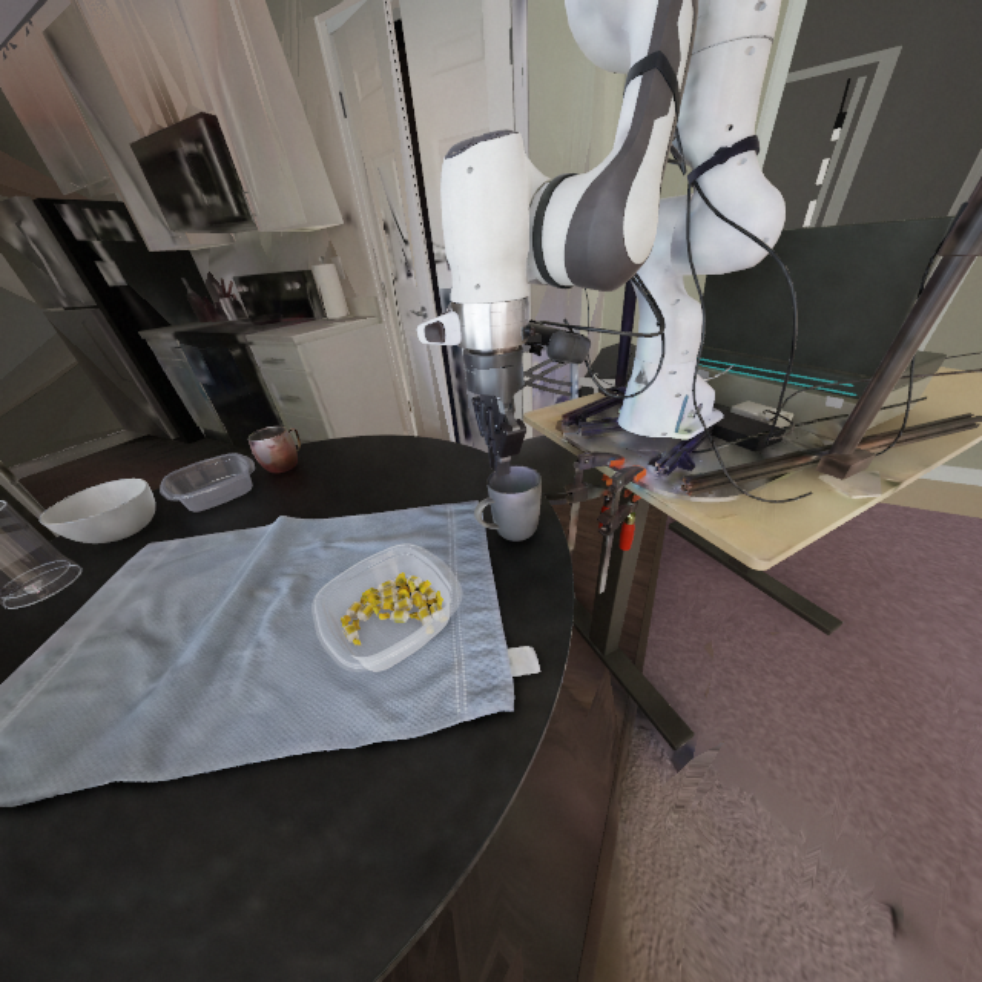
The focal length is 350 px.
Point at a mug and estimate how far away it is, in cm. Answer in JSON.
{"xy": [508, 505], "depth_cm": 55.3}
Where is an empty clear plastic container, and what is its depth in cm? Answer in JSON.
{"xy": [206, 490], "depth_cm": 73.8}
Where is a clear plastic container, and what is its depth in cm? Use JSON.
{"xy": [379, 635], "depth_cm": 47.1}
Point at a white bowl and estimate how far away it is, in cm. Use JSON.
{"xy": [106, 505], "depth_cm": 75.2}
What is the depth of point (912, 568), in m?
1.394
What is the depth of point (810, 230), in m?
0.675
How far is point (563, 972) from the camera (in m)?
0.677
